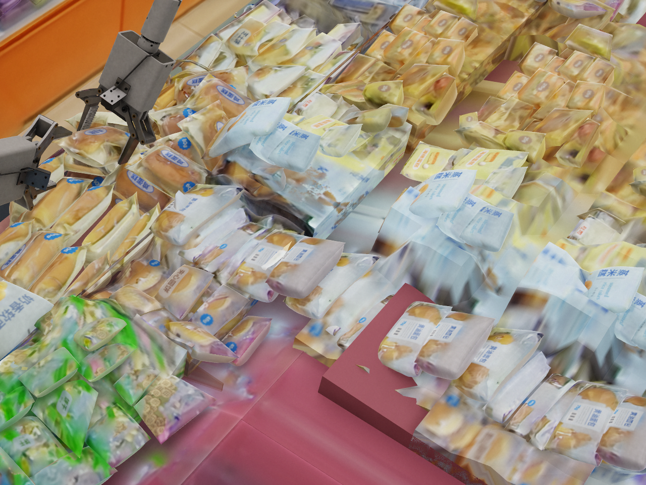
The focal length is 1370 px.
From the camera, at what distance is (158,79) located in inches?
86.26

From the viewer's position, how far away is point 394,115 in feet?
7.878

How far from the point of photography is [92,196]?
2.381 m

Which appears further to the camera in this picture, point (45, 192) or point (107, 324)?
point (45, 192)

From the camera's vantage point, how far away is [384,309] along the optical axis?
2.131 meters

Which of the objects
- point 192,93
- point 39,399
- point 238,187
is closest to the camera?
point 39,399

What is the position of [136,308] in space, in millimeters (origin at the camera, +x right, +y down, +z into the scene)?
(-285, 100, 2093)

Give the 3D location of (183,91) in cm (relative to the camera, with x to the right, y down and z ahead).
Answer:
(-26.1, -28.4, 257.5)

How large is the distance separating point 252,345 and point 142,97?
17.34 inches

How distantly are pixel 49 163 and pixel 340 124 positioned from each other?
0.521m

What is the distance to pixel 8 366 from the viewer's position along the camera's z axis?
6.611 ft

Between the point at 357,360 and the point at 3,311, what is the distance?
1.771ft

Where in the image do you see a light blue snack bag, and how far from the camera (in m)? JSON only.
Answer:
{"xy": [264, 123], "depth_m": 2.228}

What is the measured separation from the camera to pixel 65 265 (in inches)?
89.87

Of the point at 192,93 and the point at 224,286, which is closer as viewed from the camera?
the point at 224,286

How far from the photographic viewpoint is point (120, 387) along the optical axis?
2.020 meters

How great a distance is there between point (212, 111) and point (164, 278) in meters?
0.381

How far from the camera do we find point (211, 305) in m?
2.132

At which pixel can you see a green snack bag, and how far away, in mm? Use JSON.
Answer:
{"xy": [130, 388], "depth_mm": 2016}
